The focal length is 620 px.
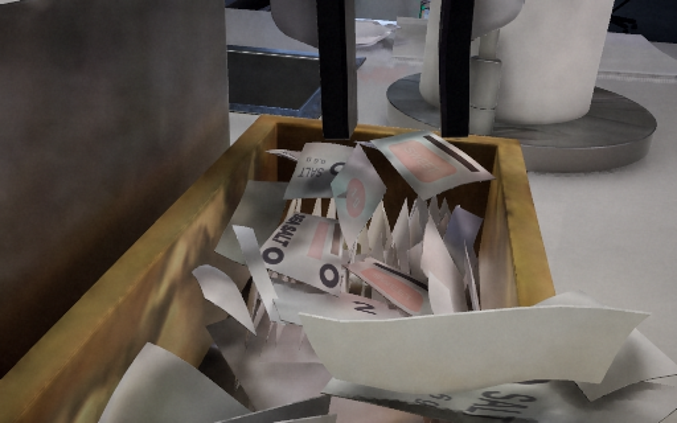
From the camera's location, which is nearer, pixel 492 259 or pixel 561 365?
pixel 561 365

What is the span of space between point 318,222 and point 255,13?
2.107 feet

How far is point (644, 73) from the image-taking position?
551 mm

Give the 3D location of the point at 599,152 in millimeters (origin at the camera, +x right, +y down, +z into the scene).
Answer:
(142, -32, 338)

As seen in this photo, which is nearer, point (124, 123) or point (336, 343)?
point (336, 343)

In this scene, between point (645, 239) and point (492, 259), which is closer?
point (492, 259)

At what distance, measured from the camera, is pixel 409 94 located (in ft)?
1.348

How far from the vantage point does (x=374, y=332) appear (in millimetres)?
71

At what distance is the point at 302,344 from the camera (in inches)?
5.89

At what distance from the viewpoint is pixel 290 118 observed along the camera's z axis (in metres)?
0.216

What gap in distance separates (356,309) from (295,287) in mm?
17

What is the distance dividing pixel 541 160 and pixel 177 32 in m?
0.232

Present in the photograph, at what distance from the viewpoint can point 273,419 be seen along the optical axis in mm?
101

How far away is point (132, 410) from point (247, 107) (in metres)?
0.329

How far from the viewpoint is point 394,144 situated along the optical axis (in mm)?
194

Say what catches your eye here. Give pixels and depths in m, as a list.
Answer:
- salt packet (312, 239): 0.155 m

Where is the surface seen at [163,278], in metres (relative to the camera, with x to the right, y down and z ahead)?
(-0.038, 0.014, 0.134)

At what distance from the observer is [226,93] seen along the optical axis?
0.206m
